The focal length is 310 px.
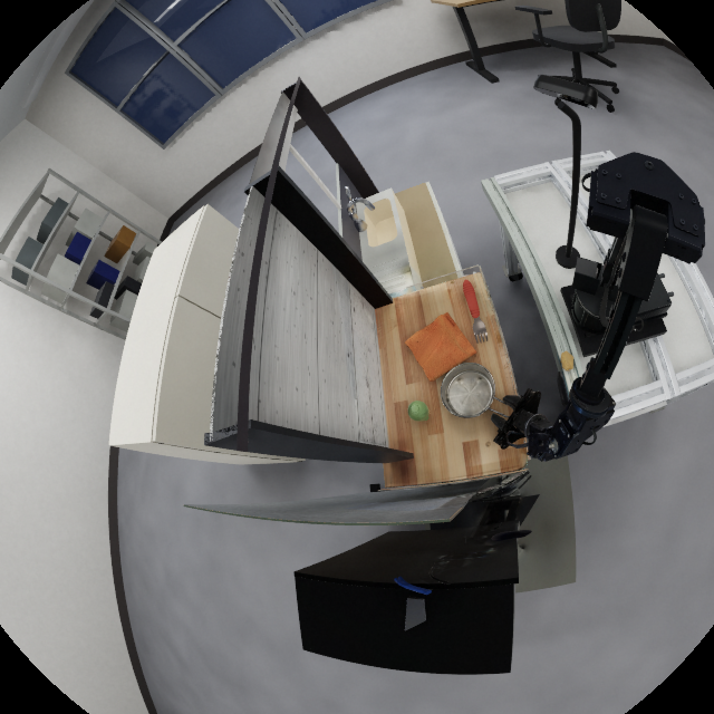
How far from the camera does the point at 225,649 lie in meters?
1.056

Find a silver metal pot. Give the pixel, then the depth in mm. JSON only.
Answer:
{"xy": [476, 382], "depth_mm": 516}

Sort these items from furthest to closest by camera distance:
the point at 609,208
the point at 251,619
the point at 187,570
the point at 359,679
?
1. the point at 187,570
2. the point at 251,619
3. the point at 359,679
4. the point at 609,208

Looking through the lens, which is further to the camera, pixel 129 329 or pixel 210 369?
pixel 129 329

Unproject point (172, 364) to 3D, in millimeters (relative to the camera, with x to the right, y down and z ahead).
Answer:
(-511, 20, 746)

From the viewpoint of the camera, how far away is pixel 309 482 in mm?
1185

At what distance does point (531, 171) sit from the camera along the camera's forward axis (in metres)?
0.610

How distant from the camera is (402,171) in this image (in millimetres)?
1535

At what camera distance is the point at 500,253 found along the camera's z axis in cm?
110.7

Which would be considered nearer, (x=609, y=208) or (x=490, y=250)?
(x=609, y=208)

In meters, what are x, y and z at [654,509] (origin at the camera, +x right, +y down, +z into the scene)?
(0.945, 0.484, 0.559)

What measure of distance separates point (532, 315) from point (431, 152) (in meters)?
1.180

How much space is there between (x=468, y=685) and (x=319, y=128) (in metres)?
1.855

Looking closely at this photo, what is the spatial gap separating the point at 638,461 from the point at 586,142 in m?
1.559

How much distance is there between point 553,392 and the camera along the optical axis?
866 millimetres

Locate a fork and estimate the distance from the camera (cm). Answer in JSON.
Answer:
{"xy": [475, 311], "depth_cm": 54.8}

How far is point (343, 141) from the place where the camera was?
692mm

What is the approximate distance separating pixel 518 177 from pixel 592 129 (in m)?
1.291

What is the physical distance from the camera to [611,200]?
148mm

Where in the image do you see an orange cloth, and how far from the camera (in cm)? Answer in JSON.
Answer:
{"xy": [426, 347], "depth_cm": 57.8}
